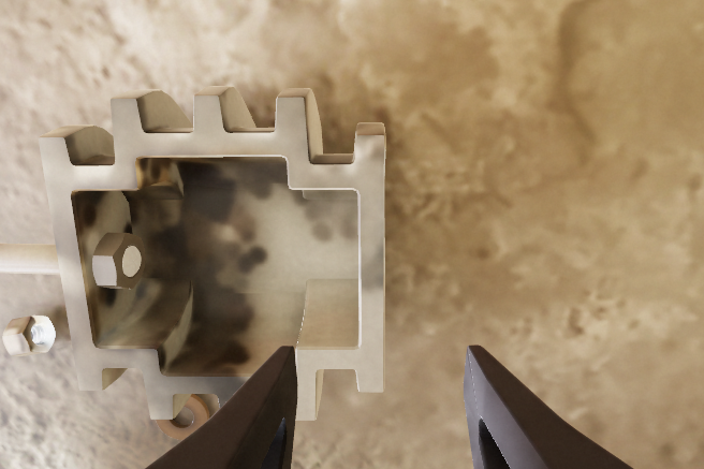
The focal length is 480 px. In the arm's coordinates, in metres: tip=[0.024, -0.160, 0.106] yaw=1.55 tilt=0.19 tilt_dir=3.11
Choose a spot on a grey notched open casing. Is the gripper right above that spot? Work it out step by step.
Grey notched open casing: pixel (266, 231)
Where the gripper would land: (377, 296)
Gap right in the picture ≈ -0.039 m
Gap up in the picture ≈ 0.011 m
Picture right, in the arm's axes = (cos(yaw), sin(yaw)) = (cos(1.55), sin(1.55)) = (0.021, 1.000)
Picture up, in the arm's axes = (-sin(yaw), cos(yaw)) = (-1.000, 0.021)
Move = gap right · picture right + gap up · picture up = -0.039 · (0.021, 1.000) + 0.011 · (-1.000, 0.021) = (-0.012, -0.039) m
Goal = tip + move = (0.024, -0.160) + (-0.012, -0.039) = (0.012, -0.199) m
Length of the move = √((-0.012)² + (-0.039)²) = 0.041 m
Lined up (within 0.02 m)? 0.041 ≥ 0.02, so no
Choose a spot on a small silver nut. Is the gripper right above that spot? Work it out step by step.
Small silver nut: pixel (26, 338)
Where the gripper would land: (377, 296)
Gap right in the picture ≈ -0.137 m
Gap up in the picture ≈ -0.032 m
Picture right, in the arm's axes = (cos(yaw), sin(yaw)) = (cos(1.55), sin(1.55)) = (0.021, 1.000)
Picture up, in the arm's axes = (-sin(yaw), cos(yaw)) = (-1.000, 0.021)
Move = gap right · picture right + gap up · picture up = -0.137 · (0.021, 1.000) + (-0.032) · (-1.000, 0.021) = (0.029, -0.138) m
Goal = tip + move = (0.024, -0.160) + (0.029, -0.138) = (0.053, -0.298) m
Length of the move = √(0.029² + (-0.138)²) = 0.141 m
Lined up (within 0.02 m)? 0.141 ≥ 0.02, so no
